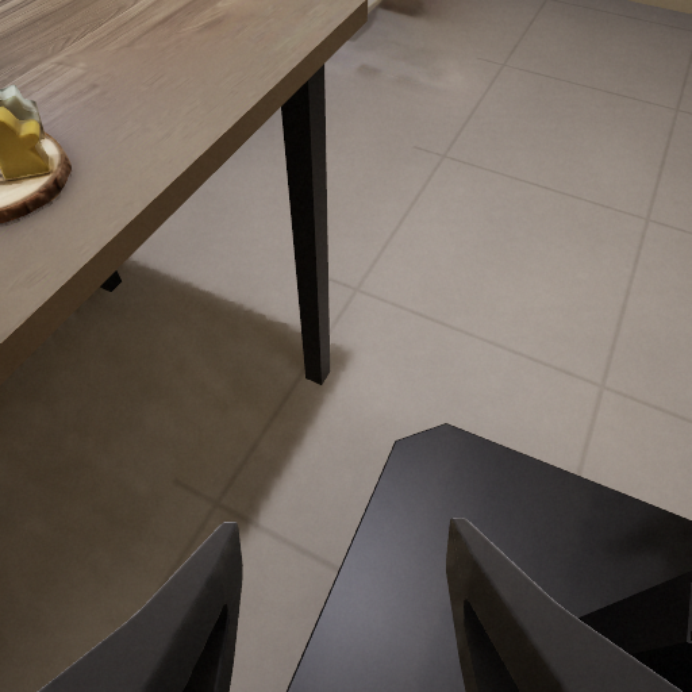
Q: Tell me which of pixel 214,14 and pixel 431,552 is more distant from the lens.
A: pixel 431,552
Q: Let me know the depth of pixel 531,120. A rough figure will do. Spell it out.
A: one hundred seventy-five centimetres
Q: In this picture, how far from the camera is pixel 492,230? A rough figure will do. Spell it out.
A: one hundred forty-five centimetres
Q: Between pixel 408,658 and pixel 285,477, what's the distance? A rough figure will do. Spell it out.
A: forty-five centimetres
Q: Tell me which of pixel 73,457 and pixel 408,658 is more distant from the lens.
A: pixel 73,457
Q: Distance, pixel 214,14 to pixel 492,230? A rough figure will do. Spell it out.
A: one hundred three centimetres
